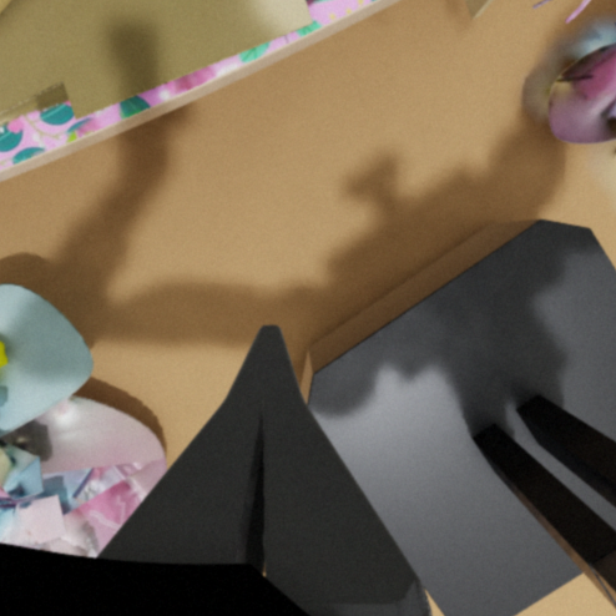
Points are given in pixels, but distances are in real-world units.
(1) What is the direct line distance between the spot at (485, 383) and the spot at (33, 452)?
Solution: approx. 92.2 cm
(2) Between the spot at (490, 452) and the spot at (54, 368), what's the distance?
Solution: approx. 78.7 cm
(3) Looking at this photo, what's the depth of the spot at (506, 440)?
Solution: approx. 84.9 cm
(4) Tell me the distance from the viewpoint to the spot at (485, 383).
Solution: approx. 90.4 cm
